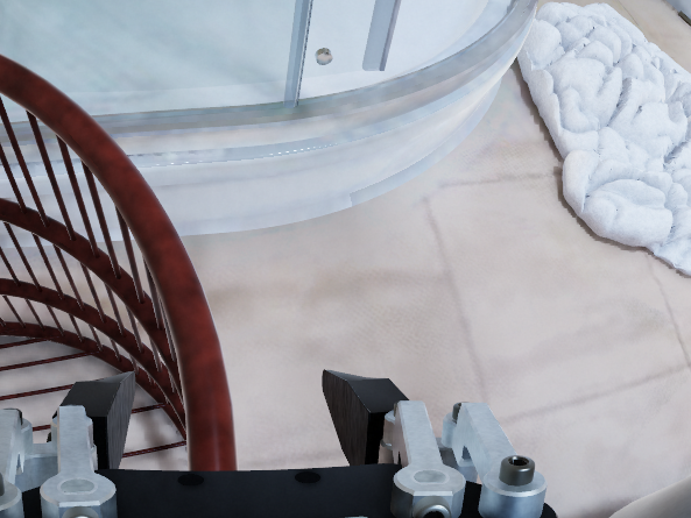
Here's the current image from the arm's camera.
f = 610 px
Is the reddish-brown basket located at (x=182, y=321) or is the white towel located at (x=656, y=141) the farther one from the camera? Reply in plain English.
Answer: Comparing the reddish-brown basket located at (x=182, y=321) with the white towel located at (x=656, y=141), the object at greater depth is the white towel.
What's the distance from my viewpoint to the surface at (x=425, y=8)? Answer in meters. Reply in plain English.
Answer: Seen from the camera, the surface at (x=425, y=8) lies at a depth of 0.824 m.
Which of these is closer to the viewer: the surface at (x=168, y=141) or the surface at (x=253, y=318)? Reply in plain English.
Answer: Looking at the surface at (x=168, y=141) and the surface at (x=253, y=318), what sits nearer the lens is the surface at (x=168, y=141).
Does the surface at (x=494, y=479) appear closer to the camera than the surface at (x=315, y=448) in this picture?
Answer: Yes
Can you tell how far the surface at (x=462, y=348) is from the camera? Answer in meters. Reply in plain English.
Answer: Looking through the camera, the surface at (x=462, y=348) is about 0.654 m away.
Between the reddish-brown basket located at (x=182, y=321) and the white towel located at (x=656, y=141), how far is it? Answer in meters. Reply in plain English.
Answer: The Euclidean distance from the white towel located at (x=656, y=141) to the reddish-brown basket located at (x=182, y=321) measures 0.815 m.
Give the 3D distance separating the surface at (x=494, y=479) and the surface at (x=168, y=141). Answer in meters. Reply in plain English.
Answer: The segment joining the surface at (x=494, y=479) and the surface at (x=168, y=141) has a length of 0.487 m.
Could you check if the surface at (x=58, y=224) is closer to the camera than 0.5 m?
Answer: Yes
